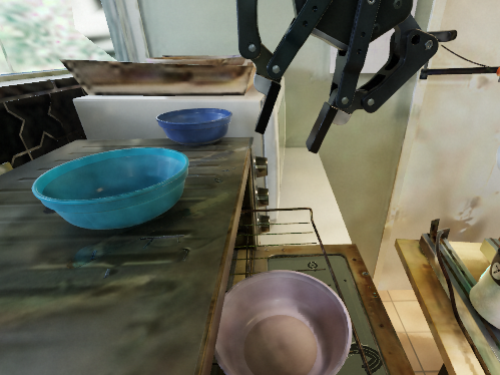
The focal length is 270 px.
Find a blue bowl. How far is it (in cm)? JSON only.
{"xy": [193, 124], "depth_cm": 38.1}
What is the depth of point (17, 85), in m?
0.492
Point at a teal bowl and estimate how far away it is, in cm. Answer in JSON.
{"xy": [101, 179], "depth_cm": 26.9}
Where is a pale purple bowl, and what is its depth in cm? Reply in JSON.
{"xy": [259, 329], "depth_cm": 25.7}
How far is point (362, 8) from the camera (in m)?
0.156
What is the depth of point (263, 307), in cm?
27.4
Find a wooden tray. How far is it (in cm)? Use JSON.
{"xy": [236, 80], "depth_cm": 52.6}
